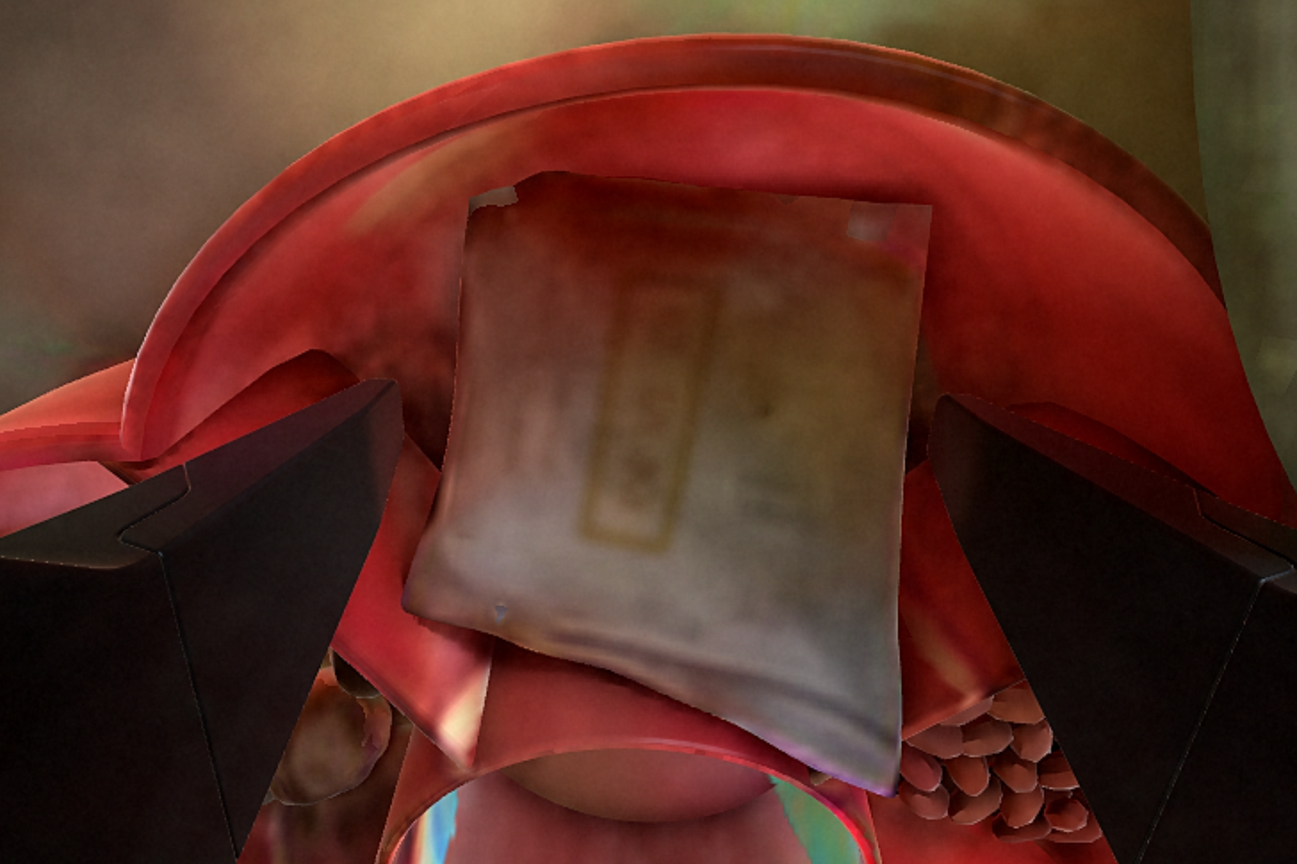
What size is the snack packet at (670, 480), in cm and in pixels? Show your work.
Real size ≈ 7.6 cm
Edge pixels: (650, 688), (700, 187)
Apparent size = √((700 − 650)² + (688 − 187)²) = 503 px
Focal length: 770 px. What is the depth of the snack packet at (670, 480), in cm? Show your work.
Depth = focal length × real size / apparent size = 770 × 7.6 / 503 = 11.6 cm
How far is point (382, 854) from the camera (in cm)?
12.6
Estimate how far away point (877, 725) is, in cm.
10.9
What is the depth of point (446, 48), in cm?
11.8
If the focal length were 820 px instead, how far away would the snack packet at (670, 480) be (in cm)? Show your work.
Depth = focal length × real size / apparent size = 820 × 7.6 / 503 = 12.4 cm
